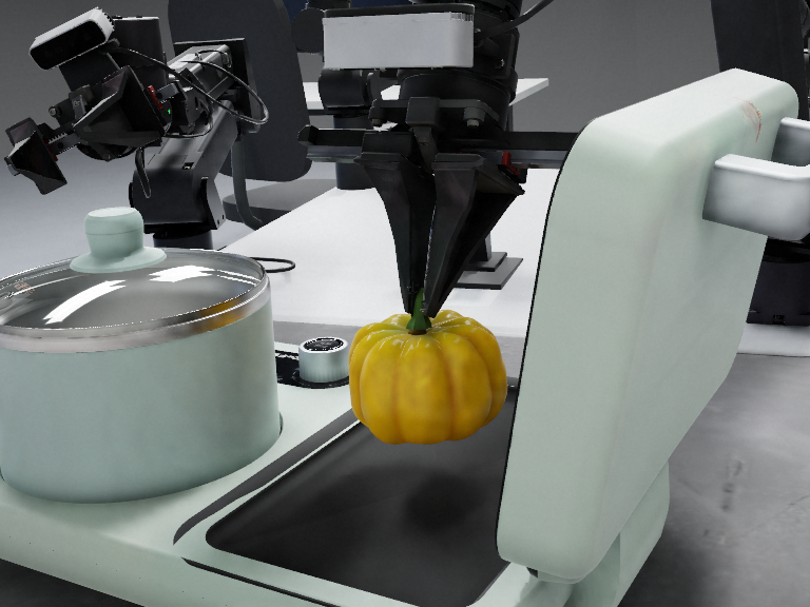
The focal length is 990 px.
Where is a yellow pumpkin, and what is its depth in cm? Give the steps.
Position in the image: (423, 373)
Edge pixels: (359, 420), (491, 330)
Size in pixels = √((491 − 359)² + (420 − 330)²) = 160 px
True size ≈ 8.1 cm
Distance from the camera = focal length × true size / size in pixels = 990 × 8.1 / 160 = 50.1 cm
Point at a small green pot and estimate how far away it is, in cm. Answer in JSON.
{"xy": [57, 417], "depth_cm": 48.5}
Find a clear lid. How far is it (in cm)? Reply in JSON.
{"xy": [117, 302], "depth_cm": 48.8}
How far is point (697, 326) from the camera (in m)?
0.412
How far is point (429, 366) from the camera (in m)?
0.478
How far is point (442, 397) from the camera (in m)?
0.479
